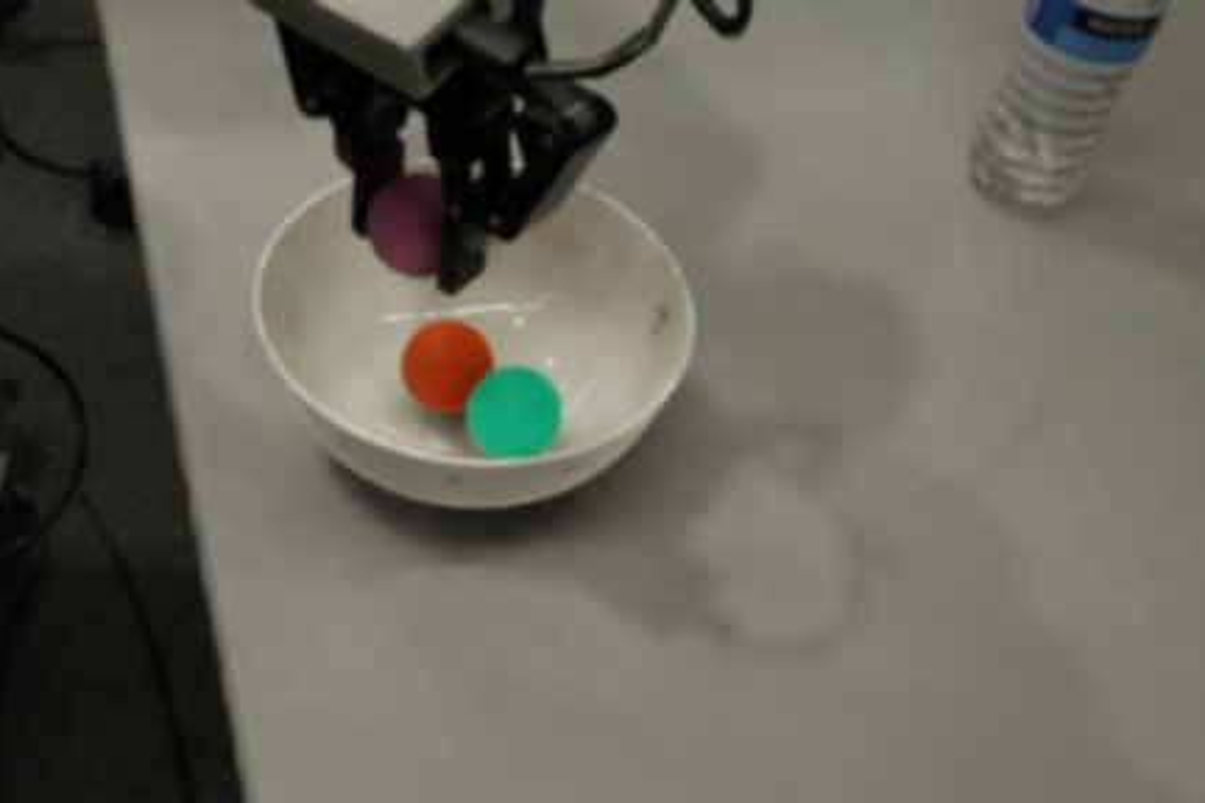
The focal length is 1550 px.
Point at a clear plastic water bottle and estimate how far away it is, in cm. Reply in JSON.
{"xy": [1013, 160], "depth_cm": 80.3}
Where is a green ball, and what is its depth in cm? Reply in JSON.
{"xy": [511, 402], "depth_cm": 62.7}
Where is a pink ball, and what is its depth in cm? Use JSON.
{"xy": [414, 218], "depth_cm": 56.3}
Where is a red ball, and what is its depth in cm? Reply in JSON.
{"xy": [453, 369], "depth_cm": 64.4}
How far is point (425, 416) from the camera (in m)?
0.669
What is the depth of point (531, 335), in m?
0.699
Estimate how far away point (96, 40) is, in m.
2.008
